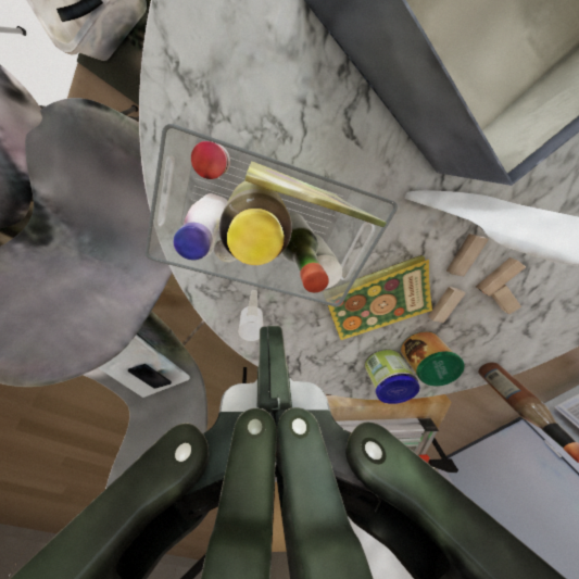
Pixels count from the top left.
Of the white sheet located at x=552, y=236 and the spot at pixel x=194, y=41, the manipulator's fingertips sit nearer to the white sheet located at x=552, y=236.
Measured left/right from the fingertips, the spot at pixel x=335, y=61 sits 4 inches right.
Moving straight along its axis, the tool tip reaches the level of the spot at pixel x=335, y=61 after 11 inches.
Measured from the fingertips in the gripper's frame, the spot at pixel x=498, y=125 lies 13 inches right, 4 inches up and 11 inches forward.
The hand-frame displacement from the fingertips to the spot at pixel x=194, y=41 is 3 inches left, 8 inches up and 11 inches forward.
